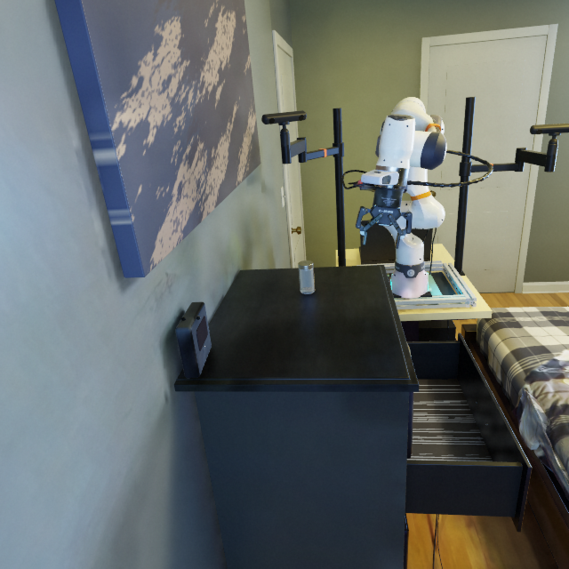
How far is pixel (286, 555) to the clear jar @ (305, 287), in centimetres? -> about 69.5 centimetres
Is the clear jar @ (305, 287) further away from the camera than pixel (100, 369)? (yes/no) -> yes
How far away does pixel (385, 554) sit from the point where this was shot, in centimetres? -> about 106.9 centimetres
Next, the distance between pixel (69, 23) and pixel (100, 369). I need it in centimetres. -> about 47.6 centimetres
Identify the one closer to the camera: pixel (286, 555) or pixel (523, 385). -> pixel (286, 555)
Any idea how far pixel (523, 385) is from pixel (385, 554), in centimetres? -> about 102.4 centimetres
